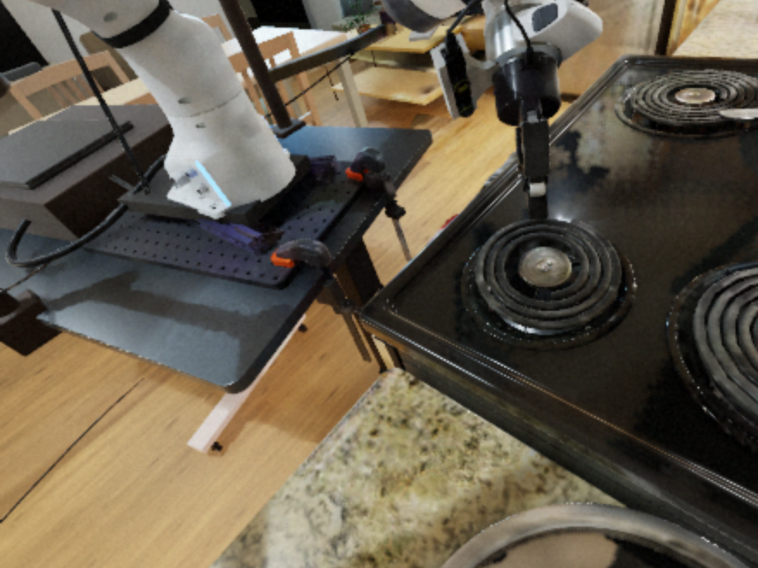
Query: I'm curious how wide the burner near 546,270 is.
Result: 14.6 cm
Query: Camera distance of the burner near 546,270?
Result: 43.2 cm
